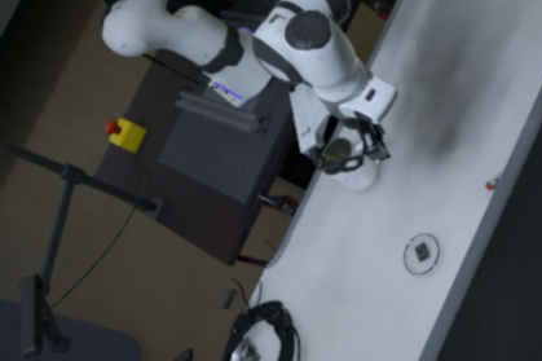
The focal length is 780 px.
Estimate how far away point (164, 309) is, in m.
3.159
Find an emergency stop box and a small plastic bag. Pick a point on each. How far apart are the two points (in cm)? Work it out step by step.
Emergency stop box: at (126, 131), depth ~ 214.6 cm
Small plastic bag: at (247, 348), depth ~ 166.9 cm
Gap across the image ~ 61.2 cm
Depth gap = 214.6 - 166.9 = 47.7 cm
Distance = sqrt(gap across the image**2 + depth gap**2) = sqrt(61.2**2 + 47.7**2) = 77.6 cm
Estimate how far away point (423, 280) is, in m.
1.450
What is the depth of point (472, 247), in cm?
91.7
